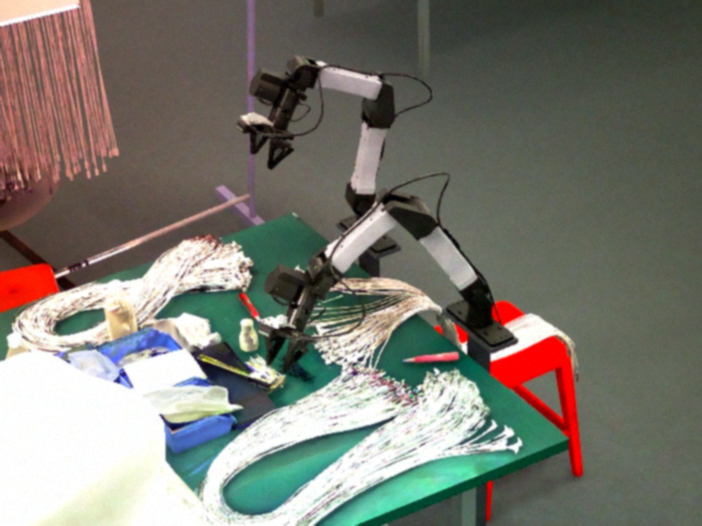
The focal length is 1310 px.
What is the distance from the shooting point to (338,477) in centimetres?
275.3

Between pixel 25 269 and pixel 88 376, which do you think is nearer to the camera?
pixel 88 376

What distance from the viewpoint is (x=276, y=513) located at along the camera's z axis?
267.4 cm

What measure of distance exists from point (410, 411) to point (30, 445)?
3.183ft

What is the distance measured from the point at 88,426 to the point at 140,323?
3.315 feet

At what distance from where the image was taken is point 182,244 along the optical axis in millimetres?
3528

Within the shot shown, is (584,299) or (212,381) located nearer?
(212,381)

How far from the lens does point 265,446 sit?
2851 millimetres

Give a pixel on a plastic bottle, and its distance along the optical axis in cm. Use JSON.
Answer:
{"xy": [121, 315], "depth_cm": 310.8}

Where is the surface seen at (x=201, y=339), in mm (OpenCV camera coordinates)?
(-366, 186, 3191)

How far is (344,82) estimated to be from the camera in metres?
3.319

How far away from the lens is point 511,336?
3157mm

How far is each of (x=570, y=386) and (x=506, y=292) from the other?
1.036 m

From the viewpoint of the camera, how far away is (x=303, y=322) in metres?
3.026

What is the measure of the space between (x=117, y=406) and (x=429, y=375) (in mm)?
926

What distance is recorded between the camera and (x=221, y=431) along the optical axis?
291.7cm

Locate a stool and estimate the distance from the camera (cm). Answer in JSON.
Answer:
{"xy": [504, 372], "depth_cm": 355.3}

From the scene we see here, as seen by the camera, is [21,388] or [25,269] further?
[25,269]

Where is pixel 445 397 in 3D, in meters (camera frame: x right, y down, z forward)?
(0.214, 0.303, 2.943)
